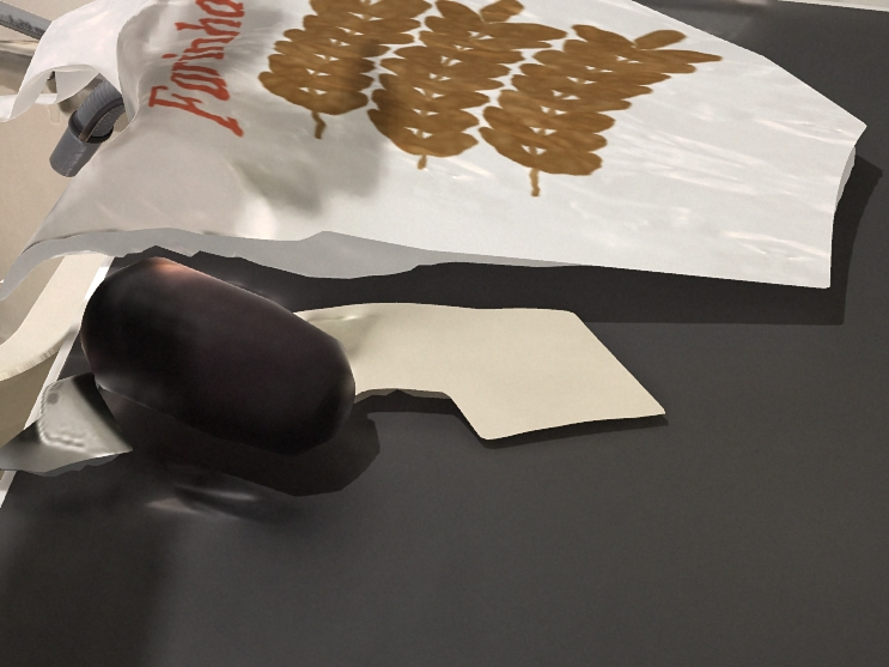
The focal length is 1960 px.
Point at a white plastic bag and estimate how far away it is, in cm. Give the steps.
Position in the image: (322, 129)
Opposite edges: (100, 149), (858, 138)
Size in the image = √((858 - 100)² + (149 - 138)²) = 758 px
Physical size ≈ 40.4 cm
Depth = focal length · physical size / size in the image = 1960 · 40.4 / 758 = 104.5 cm
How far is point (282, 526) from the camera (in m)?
0.89
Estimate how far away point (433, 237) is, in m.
0.97
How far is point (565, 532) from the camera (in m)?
0.90
